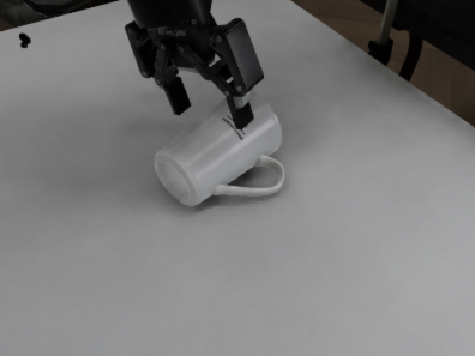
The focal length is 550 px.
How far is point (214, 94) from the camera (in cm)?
74.9
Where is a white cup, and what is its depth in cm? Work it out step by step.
Position in the image: (204, 148)
Opposite edges: (154, 158), (281, 140)
Size in the image = √((281 − 154)² + (158 − 140)²) = 128 px
Actual size ≈ 14.4 cm
Distance from the camera = focal length × actual size ÷ size in the image = 550 × 14.4 ÷ 128 = 61.9 cm
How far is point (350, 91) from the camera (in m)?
0.75
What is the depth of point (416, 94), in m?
0.75
